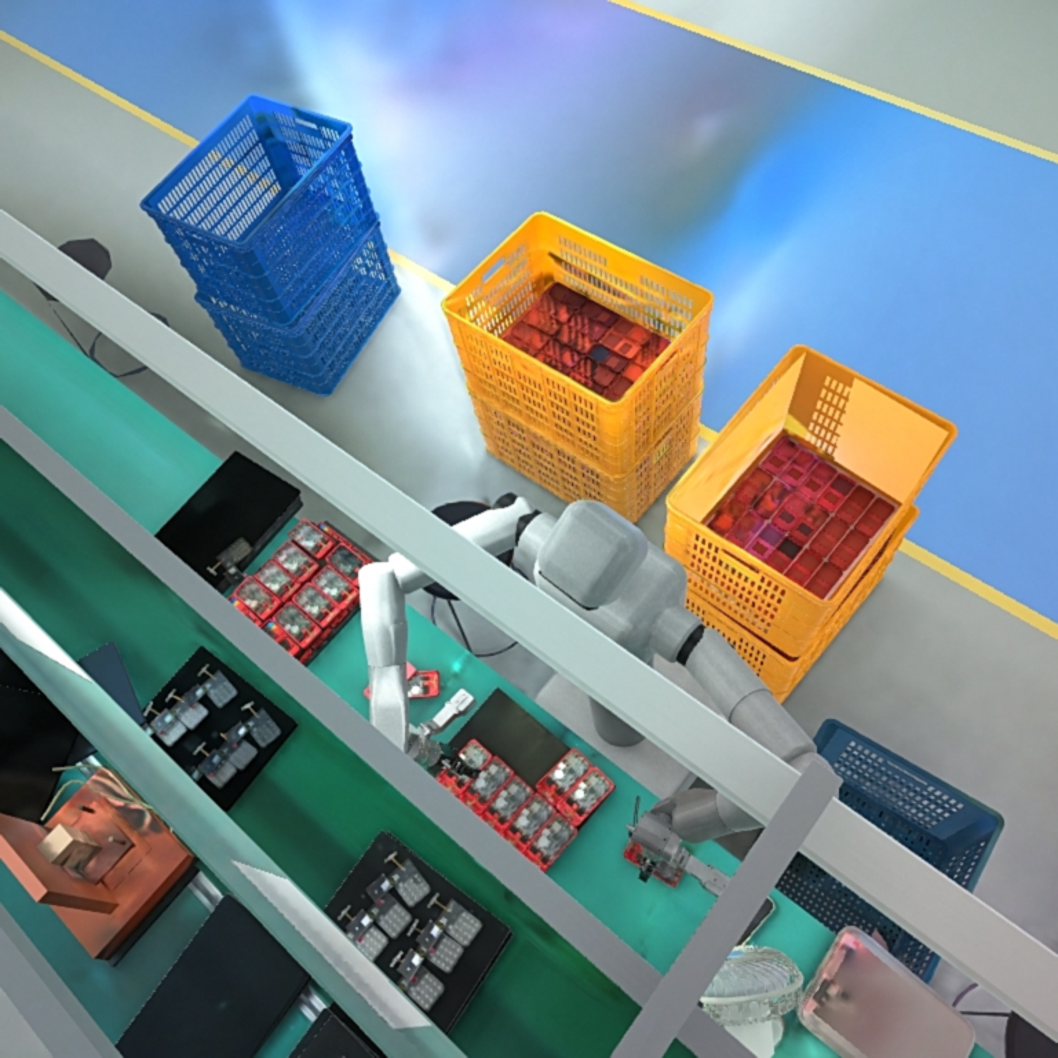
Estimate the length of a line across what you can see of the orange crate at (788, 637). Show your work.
Physical size ≈ 48.8 cm
Opposite edges: (719, 432), (880, 548)
Apparent size = √((880 - 719)² + (548 - 432)²) = 198 px
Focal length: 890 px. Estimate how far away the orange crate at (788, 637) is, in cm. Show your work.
Distance = focal length × physical size / apparent size = 890 × 48.8 / 198 = 219.4 cm
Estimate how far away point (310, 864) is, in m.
1.956
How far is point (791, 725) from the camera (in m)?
1.447
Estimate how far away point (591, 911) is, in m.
1.837
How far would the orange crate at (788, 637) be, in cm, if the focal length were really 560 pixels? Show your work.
Distance = focal length × physical size / apparent size = 560 × 48.8 / 198 = 138.0 cm
